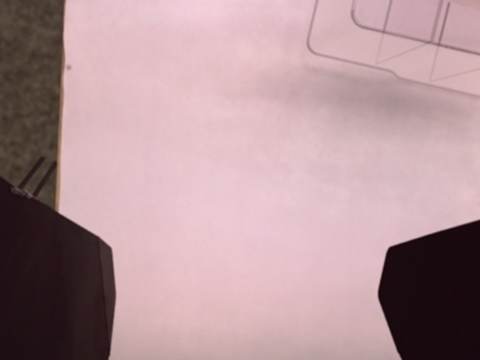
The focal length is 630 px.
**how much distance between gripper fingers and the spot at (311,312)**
around 12.7 inches

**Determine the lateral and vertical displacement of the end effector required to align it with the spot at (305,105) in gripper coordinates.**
2.5 inches to the right; 3.8 inches down

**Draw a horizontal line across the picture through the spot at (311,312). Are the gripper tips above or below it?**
above

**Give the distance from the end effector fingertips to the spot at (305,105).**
around 12.1 inches

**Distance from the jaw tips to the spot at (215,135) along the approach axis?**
around 10.8 inches

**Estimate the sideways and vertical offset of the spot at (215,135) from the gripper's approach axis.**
0.3 inches to the right; 4.5 inches down

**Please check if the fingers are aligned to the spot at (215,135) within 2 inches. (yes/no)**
no

